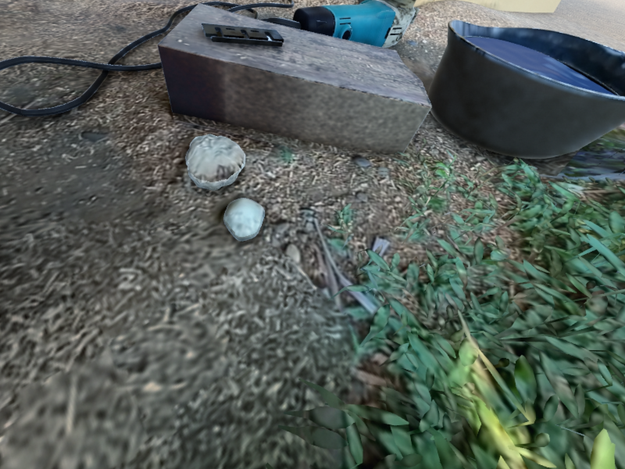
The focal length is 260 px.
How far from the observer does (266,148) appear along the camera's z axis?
264 mm

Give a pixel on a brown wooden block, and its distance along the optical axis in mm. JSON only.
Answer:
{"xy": [362, 115], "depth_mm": 264}

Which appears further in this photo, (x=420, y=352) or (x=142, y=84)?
(x=142, y=84)

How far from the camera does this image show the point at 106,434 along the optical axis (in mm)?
127

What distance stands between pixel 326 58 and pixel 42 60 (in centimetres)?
30.6

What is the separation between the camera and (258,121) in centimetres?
26.7

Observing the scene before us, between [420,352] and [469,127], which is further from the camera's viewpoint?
[469,127]

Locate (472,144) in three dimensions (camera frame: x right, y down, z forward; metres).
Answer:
(0.204, -0.122, 0.353)

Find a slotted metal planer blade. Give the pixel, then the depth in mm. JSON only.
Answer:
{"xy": [244, 34], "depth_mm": 254}

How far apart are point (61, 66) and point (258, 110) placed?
256 mm

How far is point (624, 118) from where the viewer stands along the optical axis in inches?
11.33

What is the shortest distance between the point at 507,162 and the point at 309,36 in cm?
29.6

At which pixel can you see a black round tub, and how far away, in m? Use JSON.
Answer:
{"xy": [541, 91], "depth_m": 0.270}

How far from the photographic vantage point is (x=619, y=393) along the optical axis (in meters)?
0.16

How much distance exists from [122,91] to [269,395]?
1.103 feet

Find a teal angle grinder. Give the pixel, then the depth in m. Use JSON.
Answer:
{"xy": [395, 19], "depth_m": 0.427}

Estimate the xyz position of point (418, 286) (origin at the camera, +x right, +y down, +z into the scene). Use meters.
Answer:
(0.079, 0.038, 0.215)

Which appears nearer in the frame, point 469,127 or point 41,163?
point 41,163

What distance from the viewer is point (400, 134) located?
0.29 meters

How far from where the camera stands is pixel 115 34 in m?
0.32

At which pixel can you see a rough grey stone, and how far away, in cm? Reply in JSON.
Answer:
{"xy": [225, 159], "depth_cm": 21.4}

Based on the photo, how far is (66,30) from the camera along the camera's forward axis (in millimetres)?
312

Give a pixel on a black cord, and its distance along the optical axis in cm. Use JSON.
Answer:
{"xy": [23, 59], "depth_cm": 22.4}
